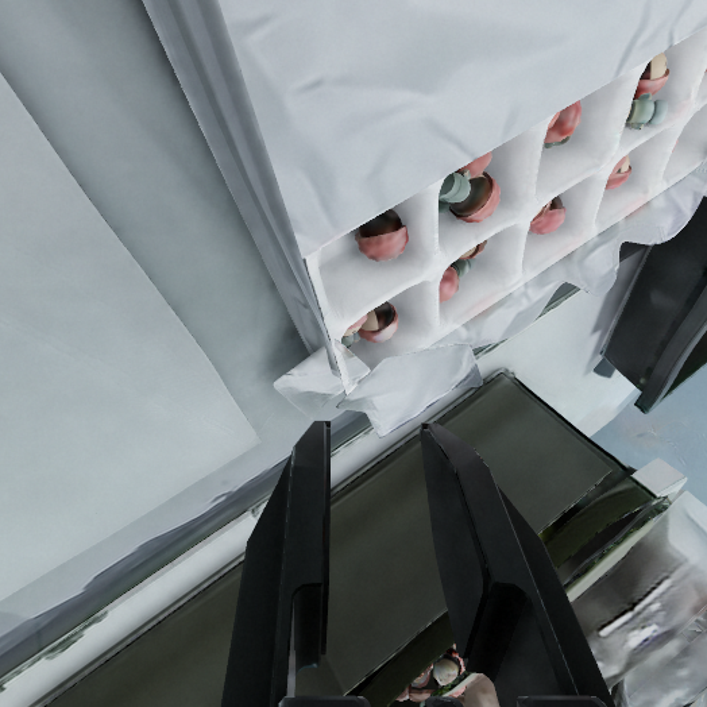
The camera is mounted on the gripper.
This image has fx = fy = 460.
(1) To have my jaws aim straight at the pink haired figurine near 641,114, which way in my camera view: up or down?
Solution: up
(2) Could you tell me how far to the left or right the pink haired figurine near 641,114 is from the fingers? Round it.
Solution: right by 0.12 m
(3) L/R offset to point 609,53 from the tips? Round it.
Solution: right by 0.08 m
